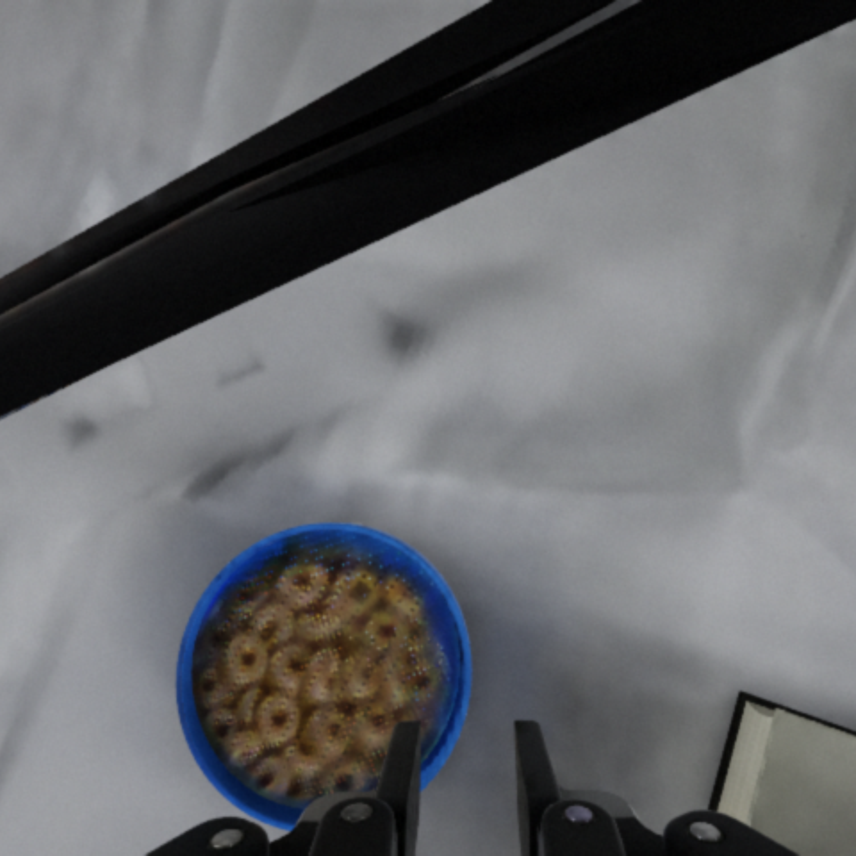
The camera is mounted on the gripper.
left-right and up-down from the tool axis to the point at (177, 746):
Left: 11.8 centimeters and down: 3.4 centimeters.
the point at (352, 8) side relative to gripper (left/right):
Left.
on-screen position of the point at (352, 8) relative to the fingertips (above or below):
Above.
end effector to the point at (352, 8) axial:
8.5 centimeters.
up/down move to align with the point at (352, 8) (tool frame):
Up: 29.6 centimeters.
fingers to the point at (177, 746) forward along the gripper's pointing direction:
9.0 centimeters.
